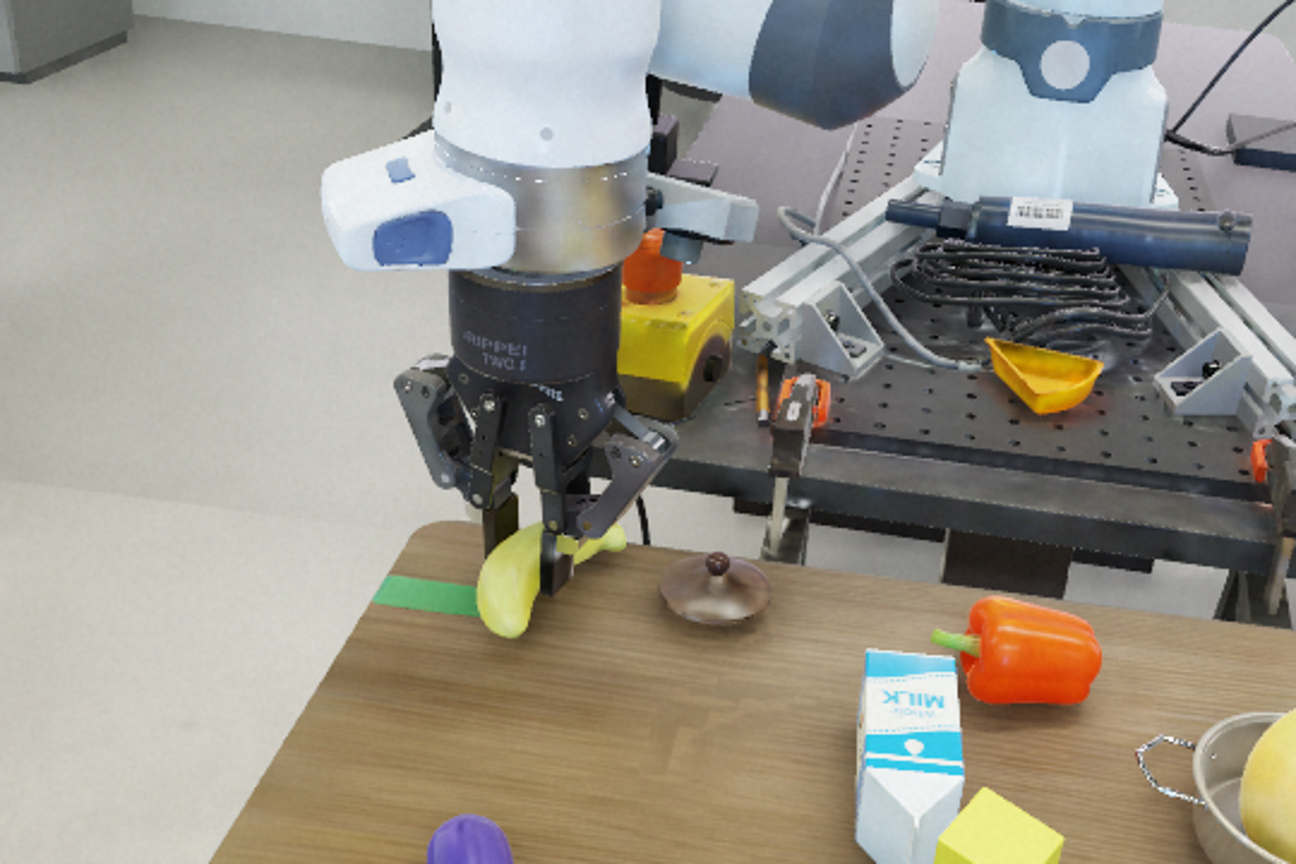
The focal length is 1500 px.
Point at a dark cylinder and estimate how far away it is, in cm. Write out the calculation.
Location: (1122, 229)
Edges: (885, 207), (1247, 244)
Apparent size = √((1247 − 885)² + (244 − 207)²) = 364 px
Real size ≈ 23.5 cm
Distance = focal length × real size ÷ apparent size = 1500 × 23.5 ÷ 364 = 96.8 cm
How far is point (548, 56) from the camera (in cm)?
55.8
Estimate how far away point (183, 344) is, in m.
2.447
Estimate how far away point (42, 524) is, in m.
1.967
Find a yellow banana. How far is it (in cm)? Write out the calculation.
Location: (495, 598)
Edges: (480, 576), (539, 580)
Apparent size = √((539 − 480)² + (580 − 576)²) = 59 px
Real size ≈ 2.8 cm
Distance = focal length × real size ÷ apparent size = 1500 × 2.8 ÷ 59 = 71.2 cm
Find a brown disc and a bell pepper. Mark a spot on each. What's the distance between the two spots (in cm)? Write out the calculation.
Brown disc: at (685, 582), depth ≈ 72.6 cm
Bell pepper: at (1014, 639), depth ≈ 66.6 cm
Difference in the image plane ≈ 15.0 cm
Depth difference = 72.6 − 66.6 = 6.0 cm
Straight-line distance = √(difference in the image plane² + depth difference²) = √(15.0² + 6.0²) = 16.2 cm
